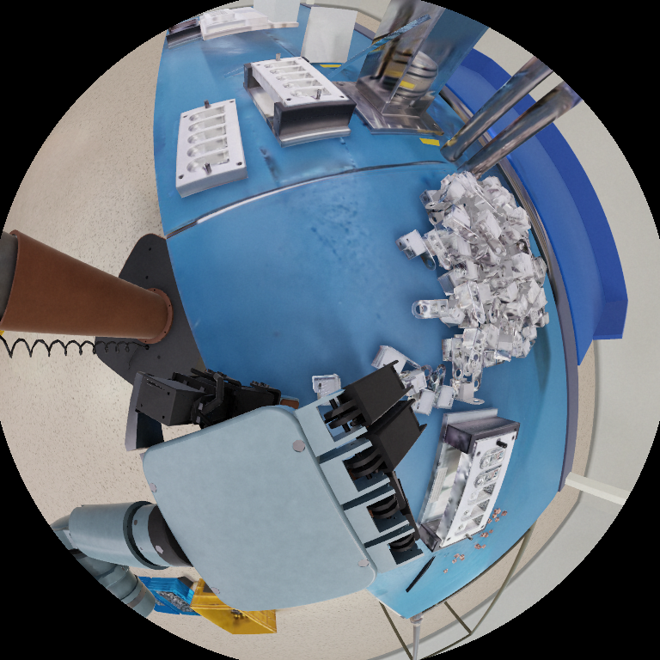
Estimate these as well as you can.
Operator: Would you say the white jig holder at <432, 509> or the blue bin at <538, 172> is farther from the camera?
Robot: the blue bin
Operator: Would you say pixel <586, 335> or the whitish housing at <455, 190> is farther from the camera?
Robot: pixel <586, 335>
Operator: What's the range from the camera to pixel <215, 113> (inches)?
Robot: 7.5 inches
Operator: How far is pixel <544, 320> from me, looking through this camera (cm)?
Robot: 24.4 centimetres
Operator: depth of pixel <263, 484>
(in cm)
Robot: 8.0 centimetres
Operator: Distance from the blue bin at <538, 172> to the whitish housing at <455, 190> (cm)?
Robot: 47.9 centimetres
